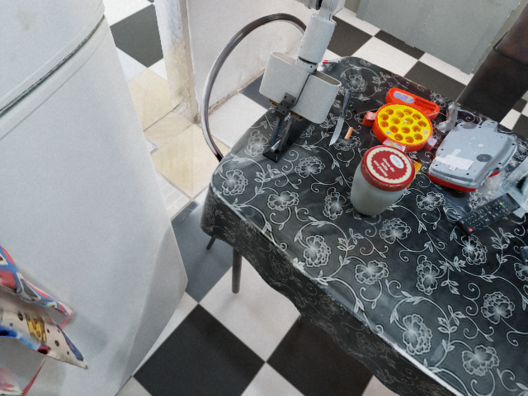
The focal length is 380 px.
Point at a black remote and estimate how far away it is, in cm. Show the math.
Pixel: (471, 225)
Opposite edges: (482, 205), (491, 223)
Span in pixels = sqrt((491 - 482)^2 + (223 - 205)^2) = 20 px
Physical span ≈ 4.4 cm
Depth = focal length * physical span / span in pixels = 380 * 4.4 / 20 = 83.6 cm
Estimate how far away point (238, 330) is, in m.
1.417
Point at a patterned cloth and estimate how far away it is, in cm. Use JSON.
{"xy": [30, 333], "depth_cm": 51.7}
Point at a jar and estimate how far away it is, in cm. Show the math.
Pixel: (365, 191)
Opposite edges: (352, 183), (392, 204)
Span in pixels = sqrt((392 - 352)^2 + (204 - 183)^2) = 45 px
Physical span ≈ 8.9 cm
Depth = focal length * physical span / span in pixels = 380 * 8.9 / 45 = 75.2 cm
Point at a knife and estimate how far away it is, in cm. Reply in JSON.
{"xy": [341, 120], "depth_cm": 97.2}
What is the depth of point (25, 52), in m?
0.408
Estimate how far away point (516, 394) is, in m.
0.659
